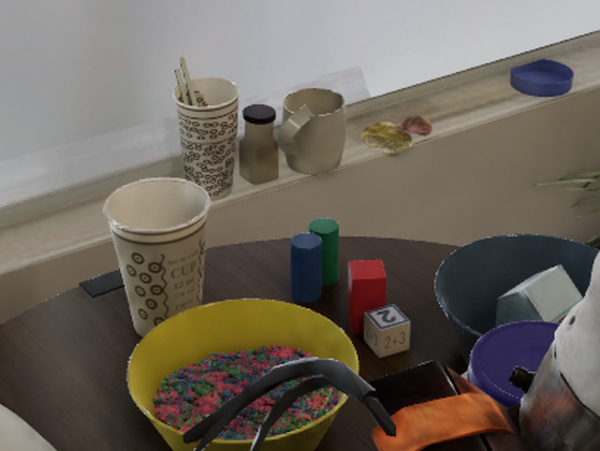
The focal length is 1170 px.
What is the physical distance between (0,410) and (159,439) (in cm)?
13.3

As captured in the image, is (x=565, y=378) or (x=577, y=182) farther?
(x=577, y=182)

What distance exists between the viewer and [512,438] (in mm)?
536

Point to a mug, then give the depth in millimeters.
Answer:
[313,153], 1635 millimeters

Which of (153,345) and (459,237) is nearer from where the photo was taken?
(153,345)

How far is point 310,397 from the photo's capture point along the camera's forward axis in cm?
90.5

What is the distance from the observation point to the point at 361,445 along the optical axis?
0.909 m

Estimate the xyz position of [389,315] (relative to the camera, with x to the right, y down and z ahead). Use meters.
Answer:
(0.077, 0.077, 1.006)

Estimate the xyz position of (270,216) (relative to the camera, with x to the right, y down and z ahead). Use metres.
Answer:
(-0.042, -0.012, 1.657)

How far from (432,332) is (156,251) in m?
0.255

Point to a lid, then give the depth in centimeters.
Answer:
(533, 83), 187.4 centimeters

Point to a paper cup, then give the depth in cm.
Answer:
[154,206], 103.7 cm

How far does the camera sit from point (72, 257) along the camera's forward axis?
1506 mm

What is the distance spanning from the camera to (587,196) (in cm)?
203.1

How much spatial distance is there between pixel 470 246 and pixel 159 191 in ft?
0.916

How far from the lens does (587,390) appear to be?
496 mm

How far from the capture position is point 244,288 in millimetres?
1097

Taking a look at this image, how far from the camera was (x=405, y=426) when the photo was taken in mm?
523

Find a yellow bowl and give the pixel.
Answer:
(329, 341)

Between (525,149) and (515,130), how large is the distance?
5.0 centimetres

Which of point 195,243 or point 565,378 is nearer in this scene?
point 565,378
